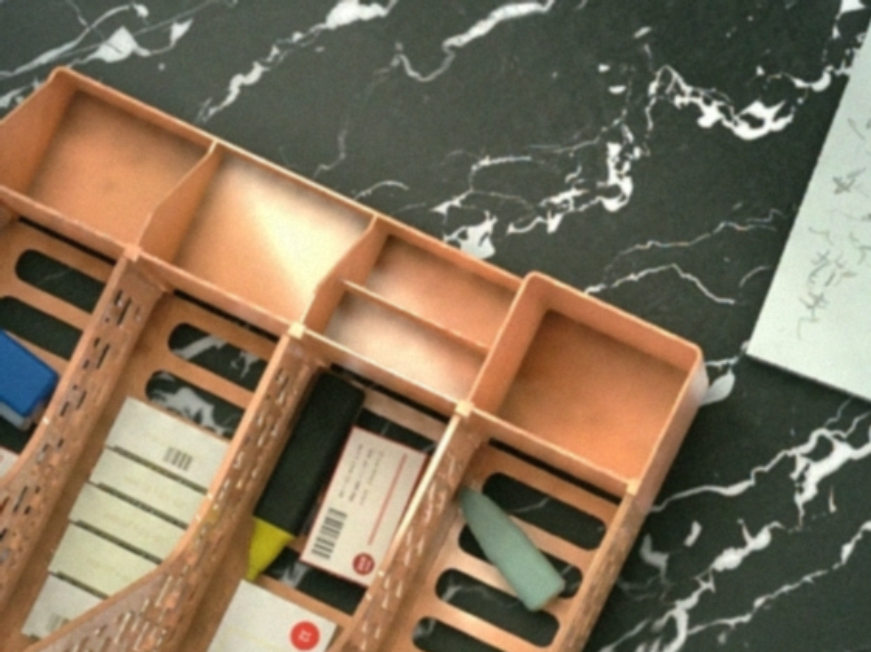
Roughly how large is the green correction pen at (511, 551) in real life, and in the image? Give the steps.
Actual span ≈ 6.5 cm
Opposite edges: (461, 489), (550, 600)
Apparent span = √((550 − 461)² + (600 − 489)²) = 142 px
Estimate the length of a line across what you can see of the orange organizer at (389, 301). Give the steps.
Actual span ≈ 28.9 cm
Opposite edges: (49, 404), (698, 404)
Apparent span = 698 − 49 = 649 px
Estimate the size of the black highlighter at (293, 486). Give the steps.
Actual span ≈ 9.9 cm
Opposite edges: (249, 579), (345, 381)
Apparent span = √((345 − 249)² + (579 − 381)²) = 220 px
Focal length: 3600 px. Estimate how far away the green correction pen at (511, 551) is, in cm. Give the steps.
Distance from the camera = focal length × actual span / apparent span = 3600 × 6.5 / 142 = 164.8 cm
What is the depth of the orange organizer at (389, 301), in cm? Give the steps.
Distance from the camera = focal length × actual span / apparent span = 3600 × 28.9 / 649 = 160.3 cm
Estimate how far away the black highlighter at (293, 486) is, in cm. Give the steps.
Distance from the camera = focal length × actual span / apparent span = 3600 × 9.9 / 220 = 162.0 cm
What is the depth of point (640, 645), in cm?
161.4
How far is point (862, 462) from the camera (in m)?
1.616
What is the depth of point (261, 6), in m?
1.673
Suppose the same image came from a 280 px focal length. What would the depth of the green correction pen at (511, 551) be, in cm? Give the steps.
Distance from the camera = focal length × actual span / apparent span = 280 × 6.5 / 142 = 12.8 cm
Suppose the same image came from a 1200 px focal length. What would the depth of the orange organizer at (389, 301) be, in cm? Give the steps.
Distance from the camera = focal length × actual span / apparent span = 1200 × 28.9 / 649 = 53.4 cm
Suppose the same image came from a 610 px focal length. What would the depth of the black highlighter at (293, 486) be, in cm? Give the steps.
Distance from the camera = focal length × actual span / apparent span = 610 × 9.9 / 220 = 27.4 cm
